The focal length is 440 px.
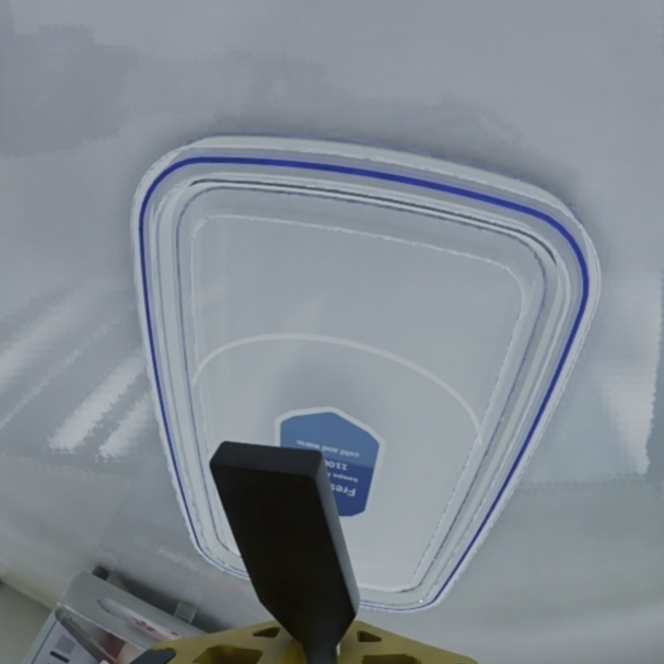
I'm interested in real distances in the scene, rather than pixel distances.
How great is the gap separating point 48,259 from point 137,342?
48 millimetres

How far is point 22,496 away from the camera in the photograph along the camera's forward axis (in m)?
0.261

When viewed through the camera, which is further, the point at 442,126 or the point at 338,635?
the point at 442,126

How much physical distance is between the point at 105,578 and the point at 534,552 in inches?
12.33

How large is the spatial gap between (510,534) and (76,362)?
19.5 centimetres

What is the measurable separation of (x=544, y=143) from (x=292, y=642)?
125mm

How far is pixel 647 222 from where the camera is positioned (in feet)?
0.293

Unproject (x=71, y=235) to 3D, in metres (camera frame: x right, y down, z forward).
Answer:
(-0.091, -0.033, 0.131)

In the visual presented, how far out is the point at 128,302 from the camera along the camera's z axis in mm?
139

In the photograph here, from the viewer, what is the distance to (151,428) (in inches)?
6.68

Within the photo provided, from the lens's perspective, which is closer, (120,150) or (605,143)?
(605,143)

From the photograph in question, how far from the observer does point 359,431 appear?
0.128 metres

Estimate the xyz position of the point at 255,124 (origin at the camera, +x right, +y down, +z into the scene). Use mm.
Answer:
(-20, -53, 101)

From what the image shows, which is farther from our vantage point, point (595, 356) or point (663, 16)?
point (595, 356)

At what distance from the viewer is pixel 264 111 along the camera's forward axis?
9.9 centimetres

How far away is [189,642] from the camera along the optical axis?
68 mm

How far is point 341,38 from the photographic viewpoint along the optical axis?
0.086 meters
